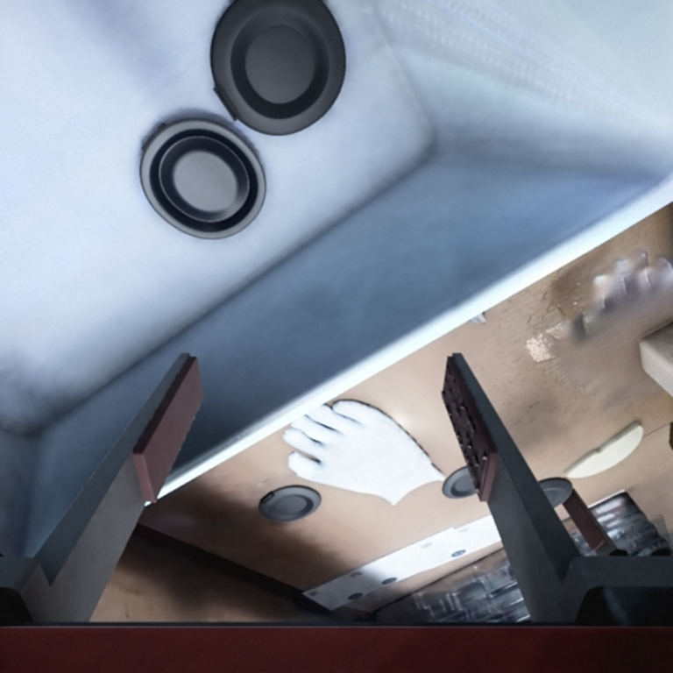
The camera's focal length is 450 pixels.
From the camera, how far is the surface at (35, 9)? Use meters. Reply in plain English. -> The surface at (35, 9) is at a depth of 0.198 m.
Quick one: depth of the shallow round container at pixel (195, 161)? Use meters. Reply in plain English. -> The distance between the camera and the shallow round container at pixel (195, 161) comes out to 0.247 m.
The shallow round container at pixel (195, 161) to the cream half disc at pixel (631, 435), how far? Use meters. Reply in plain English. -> As the crow flies, the shallow round container at pixel (195, 161) to the cream half disc at pixel (631, 435) is 0.549 m.
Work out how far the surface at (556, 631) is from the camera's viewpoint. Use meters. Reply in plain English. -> The distance between the lens and the surface at (556, 631) is 0.070 m.
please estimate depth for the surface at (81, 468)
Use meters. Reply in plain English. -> The camera sees the surface at (81, 468) at a depth of 0.281 m.
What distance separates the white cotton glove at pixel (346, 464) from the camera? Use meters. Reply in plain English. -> The distance between the lens and the white cotton glove at pixel (346, 464) is 0.449 m.
